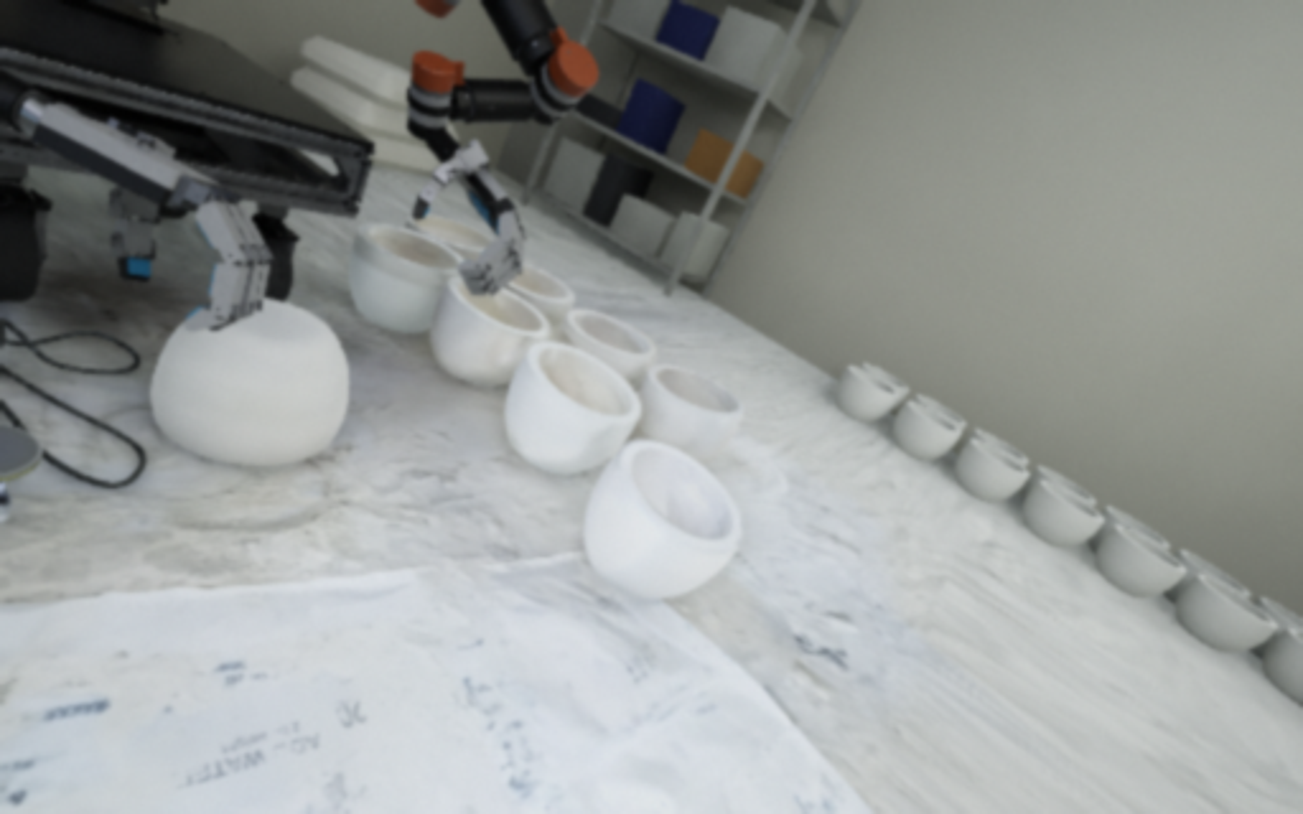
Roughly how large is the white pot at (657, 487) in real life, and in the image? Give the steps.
Physical size: about 24.1 cm
Opposite edges: (602, 577), (708, 470)
Apparent size = sqrt((708 - 602)^2 + (577 - 470)^2) = 151 px
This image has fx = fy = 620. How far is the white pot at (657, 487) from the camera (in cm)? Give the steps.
Distance = focal length * physical size / apparent size = 620 * 24.1 / 151 = 99.0 cm
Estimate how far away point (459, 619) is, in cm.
72.5
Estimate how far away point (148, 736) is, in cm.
49.0
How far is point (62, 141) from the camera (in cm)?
56.9
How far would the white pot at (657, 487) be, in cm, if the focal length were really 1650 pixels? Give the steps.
Distance = focal length * physical size / apparent size = 1650 * 24.1 / 151 = 263.3 cm
